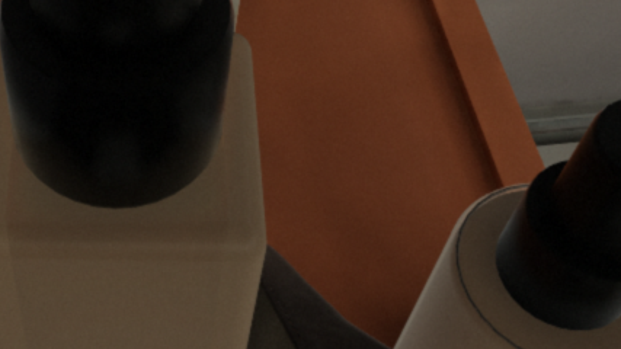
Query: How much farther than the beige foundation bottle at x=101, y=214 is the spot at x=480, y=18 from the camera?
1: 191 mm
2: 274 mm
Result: 1
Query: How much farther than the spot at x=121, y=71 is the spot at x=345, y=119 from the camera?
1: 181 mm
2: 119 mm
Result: 1
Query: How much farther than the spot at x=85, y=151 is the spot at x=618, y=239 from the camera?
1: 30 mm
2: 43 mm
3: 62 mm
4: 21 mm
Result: 3
